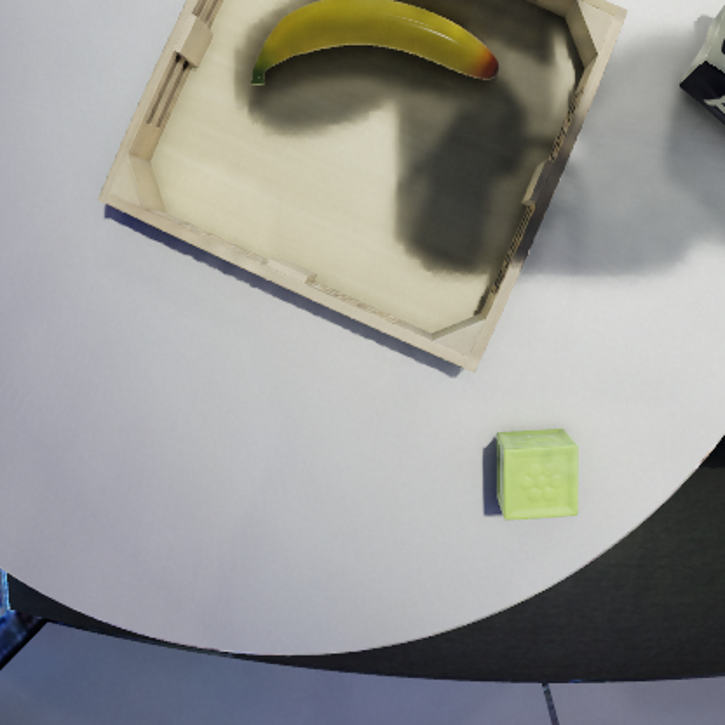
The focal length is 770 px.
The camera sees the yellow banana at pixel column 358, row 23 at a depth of 508 millimeters.
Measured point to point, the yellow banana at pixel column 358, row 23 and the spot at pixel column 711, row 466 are 1134 millimeters apart.
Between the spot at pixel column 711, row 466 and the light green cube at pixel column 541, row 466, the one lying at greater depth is the spot at pixel column 711, row 466.
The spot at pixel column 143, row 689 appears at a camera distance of 1279 millimeters.
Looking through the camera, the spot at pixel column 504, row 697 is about 1341 millimeters away.
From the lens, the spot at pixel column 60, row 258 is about 593 millimeters away.
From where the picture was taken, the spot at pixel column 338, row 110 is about 553 millimeters away.
